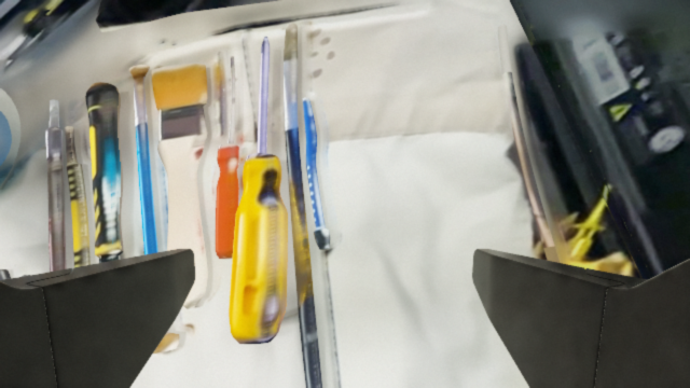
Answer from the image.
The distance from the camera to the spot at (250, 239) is 185 millimetres.
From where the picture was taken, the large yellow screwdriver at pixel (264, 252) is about 184 millimetres away.
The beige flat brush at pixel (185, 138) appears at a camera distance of 219 millimetres.
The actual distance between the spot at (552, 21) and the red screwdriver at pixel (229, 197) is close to 229 millimetres.
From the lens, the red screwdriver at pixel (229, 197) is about 205 millimetres away.
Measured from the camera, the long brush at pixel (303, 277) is 196 millimetres away.
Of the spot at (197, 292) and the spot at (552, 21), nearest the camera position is the spot at (197, 292).
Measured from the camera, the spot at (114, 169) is 211 millimetres away.
